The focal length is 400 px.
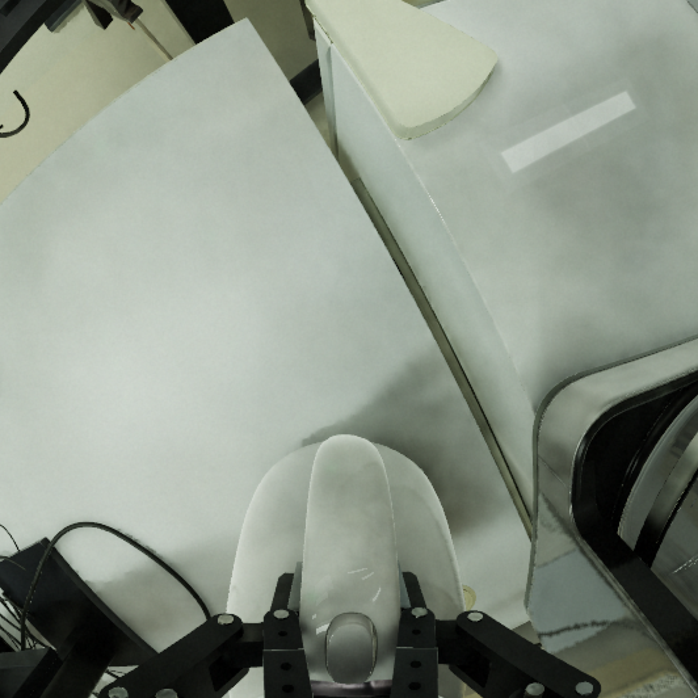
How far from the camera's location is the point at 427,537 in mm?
210

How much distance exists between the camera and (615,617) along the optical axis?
4.45 inches

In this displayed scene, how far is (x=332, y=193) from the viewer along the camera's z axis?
1.006ft

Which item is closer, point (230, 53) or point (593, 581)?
point (593, 581)

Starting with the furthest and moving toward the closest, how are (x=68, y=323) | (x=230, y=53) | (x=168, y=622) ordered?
(x=168, y=622) → (x=68, y=323) → (x=230, y=53)

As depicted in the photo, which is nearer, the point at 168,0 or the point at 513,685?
the point at 513,685

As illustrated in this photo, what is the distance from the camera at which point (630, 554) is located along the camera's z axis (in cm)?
12.7

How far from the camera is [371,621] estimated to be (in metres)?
0.11

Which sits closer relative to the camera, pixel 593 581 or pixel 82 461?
pixel 593 581

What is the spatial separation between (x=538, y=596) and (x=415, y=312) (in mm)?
237

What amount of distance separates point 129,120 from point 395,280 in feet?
0.97

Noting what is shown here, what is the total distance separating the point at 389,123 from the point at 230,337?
0.22 metres

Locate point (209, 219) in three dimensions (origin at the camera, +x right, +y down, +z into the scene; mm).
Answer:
(-120, -108, 310)

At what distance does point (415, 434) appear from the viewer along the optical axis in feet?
1.13

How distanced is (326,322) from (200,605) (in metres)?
0.37

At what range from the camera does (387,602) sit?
0.371 feet

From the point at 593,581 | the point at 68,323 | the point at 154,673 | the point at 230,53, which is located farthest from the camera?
the point at 68,323

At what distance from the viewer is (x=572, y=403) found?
17.4cm

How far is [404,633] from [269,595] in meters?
0.08

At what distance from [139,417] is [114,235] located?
17.5 centimetres

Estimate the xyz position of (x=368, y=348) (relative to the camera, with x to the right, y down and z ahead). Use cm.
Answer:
(1.6, -0.1, 33.0)

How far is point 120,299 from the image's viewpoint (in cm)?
32.3

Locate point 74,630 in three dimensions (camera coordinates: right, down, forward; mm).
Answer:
(-400, 440, 389)
